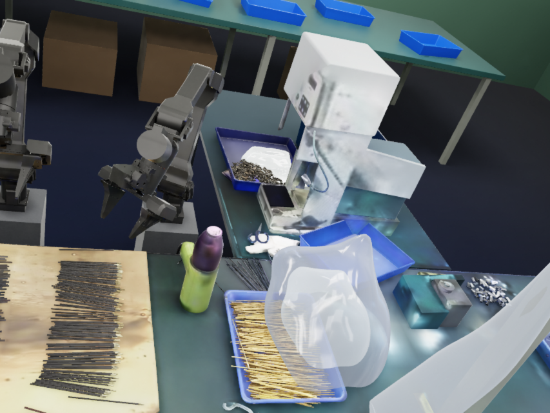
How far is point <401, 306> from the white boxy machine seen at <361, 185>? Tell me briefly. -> I get 1.1ft.
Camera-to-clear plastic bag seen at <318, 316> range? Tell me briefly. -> The depth is 3.6ft.
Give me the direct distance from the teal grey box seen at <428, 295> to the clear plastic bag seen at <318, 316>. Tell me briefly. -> Approximately 1.3ft.
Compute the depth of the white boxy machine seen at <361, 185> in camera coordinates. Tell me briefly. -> About 4.9ft from the camera.
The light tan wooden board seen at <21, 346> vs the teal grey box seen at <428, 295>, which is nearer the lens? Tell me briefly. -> That would be the light tan wooden board.
